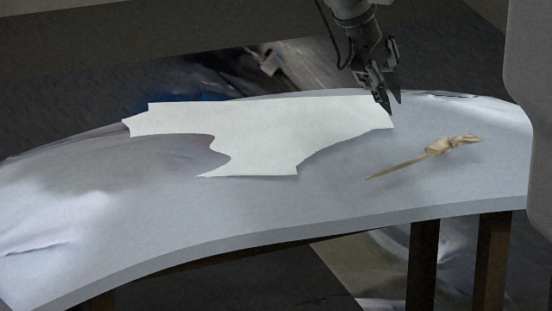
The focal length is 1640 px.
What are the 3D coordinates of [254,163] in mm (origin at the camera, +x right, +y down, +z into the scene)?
(-34, 13, 2546)

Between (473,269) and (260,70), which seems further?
(260,70)

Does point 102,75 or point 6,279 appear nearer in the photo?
point 6,279

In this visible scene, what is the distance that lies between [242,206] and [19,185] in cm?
35.1

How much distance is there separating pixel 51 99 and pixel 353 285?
3.609 ft

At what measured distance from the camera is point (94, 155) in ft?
8.407

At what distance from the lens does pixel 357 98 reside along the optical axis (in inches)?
108.60

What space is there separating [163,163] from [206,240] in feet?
0.646

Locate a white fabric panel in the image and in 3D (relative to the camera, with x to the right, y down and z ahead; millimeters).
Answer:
(254, 127), at (-34, -46, 2659)

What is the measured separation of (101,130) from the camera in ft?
8.755

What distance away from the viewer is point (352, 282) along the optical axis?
3.354 meters

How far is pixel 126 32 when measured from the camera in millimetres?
4449

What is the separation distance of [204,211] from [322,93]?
479mm

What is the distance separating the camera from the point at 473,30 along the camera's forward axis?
4504 millimetres

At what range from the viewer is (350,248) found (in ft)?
11.399

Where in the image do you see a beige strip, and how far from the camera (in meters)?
(432, 150), 2.594 meters

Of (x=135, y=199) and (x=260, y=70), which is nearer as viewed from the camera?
(x=135, y=199)

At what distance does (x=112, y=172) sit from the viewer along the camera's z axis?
2.508 metres

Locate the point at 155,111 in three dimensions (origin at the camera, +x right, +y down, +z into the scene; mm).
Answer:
(-199, -73, 2706)
